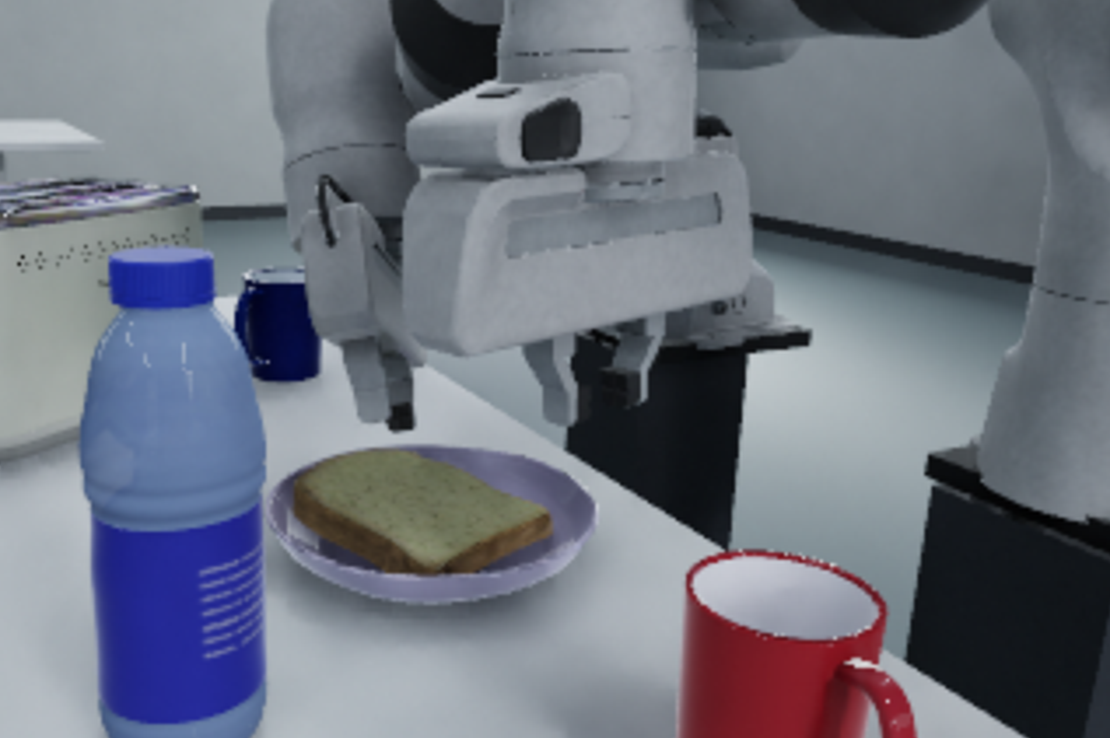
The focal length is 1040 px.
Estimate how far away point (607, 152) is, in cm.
43.0
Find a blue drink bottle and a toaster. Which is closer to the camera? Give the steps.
Blue drink bottle: pixel (155, 466), depth: about 39.3 cm
Toaster: pixel (15, 274), depth: about 72.3 cm
Compare the depths: 39.3 < 72.3
Closer: blue drink bottle
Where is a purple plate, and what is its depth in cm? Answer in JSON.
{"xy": [565, 501], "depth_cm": 66.1}
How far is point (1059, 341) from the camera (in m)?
0.677
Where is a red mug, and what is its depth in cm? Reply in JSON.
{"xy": [782, 718], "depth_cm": 36.7}
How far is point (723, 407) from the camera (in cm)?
113.8
